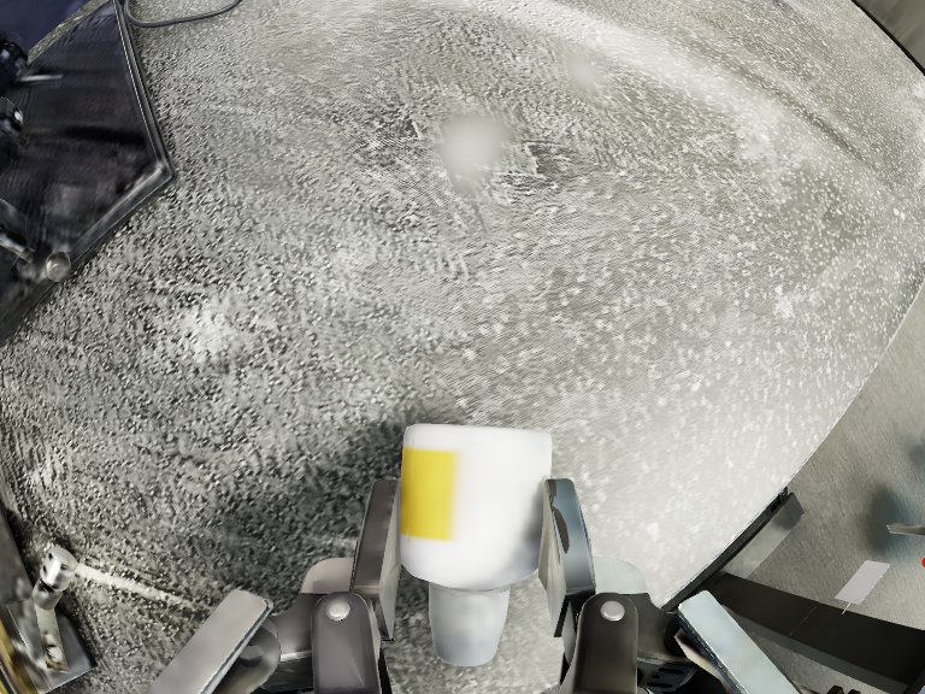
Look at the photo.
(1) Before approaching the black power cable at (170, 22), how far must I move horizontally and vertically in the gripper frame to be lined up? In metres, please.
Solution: 0.204 m left and 0.195 m up
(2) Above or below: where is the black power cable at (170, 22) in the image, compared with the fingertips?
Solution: above
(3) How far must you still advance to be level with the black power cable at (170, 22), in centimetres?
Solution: 20.7 cm
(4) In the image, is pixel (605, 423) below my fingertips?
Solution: no
